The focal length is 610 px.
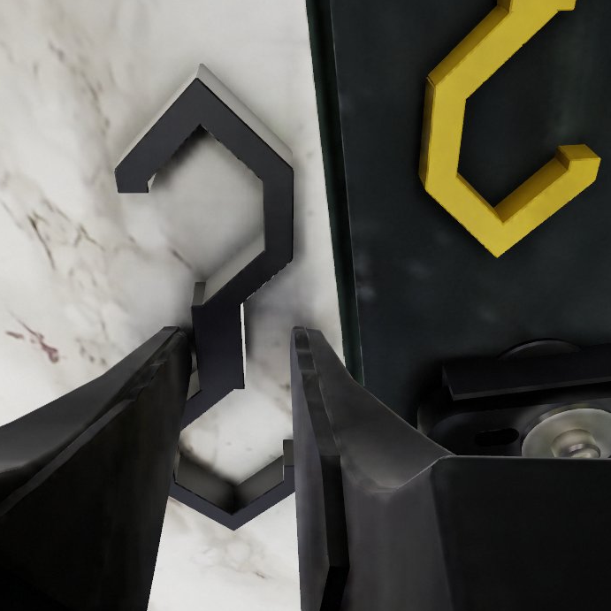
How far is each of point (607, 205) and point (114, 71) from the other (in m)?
0.106

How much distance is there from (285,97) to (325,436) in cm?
6.7

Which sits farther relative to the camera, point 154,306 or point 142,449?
point 154,306

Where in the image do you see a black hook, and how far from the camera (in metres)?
(229,375), 0.146 metres

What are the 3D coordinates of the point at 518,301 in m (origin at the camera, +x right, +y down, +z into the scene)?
(0.052, -0.001, 0.149)

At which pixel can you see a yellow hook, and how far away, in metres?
(514,1), 0.103 metres

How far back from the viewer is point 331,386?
105mm

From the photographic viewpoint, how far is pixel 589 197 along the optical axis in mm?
133

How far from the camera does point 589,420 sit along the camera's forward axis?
0.146 metres

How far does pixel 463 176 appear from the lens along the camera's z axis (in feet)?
0.423

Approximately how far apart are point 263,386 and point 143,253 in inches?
1.94

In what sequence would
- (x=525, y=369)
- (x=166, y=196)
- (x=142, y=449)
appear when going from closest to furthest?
1. (x=142, y=449)
2. (x=166, y=196)
3. (x=525, y=369)

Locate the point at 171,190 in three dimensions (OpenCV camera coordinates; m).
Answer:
(-0.028, -0.024, 0.128)

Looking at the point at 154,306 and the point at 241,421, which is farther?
the point at 241,421

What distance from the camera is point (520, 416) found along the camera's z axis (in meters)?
0.149

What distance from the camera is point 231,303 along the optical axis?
0.133 m

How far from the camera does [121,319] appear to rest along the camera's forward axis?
0.484 ft

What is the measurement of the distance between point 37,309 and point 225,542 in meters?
0.105

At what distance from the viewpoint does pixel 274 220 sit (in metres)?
0.122
